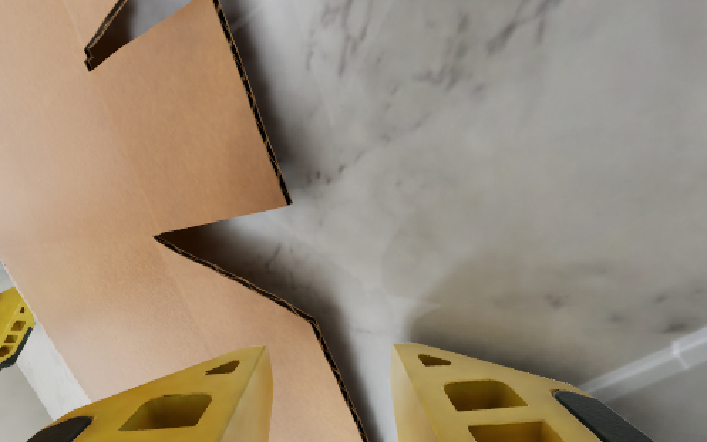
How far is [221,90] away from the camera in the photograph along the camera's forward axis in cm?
8.6

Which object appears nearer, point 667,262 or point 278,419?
point 667,262

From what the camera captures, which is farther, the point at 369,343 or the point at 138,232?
the point at 138,232

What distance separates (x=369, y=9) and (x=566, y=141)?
0.039 meters

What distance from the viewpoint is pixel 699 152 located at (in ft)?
0.170

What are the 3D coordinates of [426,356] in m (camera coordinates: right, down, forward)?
(0.014, 0.026, 0.083)

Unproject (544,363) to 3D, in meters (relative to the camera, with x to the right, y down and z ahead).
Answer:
(0.034, 0.025, 0.076)

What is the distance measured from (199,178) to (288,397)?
0.212ft

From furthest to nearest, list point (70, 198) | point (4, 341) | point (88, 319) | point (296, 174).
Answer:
1. point (4, 341)
2. point (88, 319)
3. point (70, 198)
4. point (296, 174)

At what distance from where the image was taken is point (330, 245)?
0.100 metres

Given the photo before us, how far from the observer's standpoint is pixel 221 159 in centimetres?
9.4

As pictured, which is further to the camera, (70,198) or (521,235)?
(70,198)

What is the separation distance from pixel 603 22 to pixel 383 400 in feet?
0.306

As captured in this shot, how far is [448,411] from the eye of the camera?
0.202 feet

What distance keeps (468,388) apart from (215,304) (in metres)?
0.074

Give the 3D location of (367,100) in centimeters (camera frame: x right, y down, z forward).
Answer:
(0.3, -2.2, 7.9)

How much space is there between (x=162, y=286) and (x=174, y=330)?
0.066 feet

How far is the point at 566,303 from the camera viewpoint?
69mm

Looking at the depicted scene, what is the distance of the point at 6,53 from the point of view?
13.7cm

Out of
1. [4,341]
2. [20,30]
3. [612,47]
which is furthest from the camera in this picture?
[4,341]

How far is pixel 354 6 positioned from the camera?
0.241 feet

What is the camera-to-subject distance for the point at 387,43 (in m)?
0.072

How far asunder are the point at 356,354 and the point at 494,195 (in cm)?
5.9
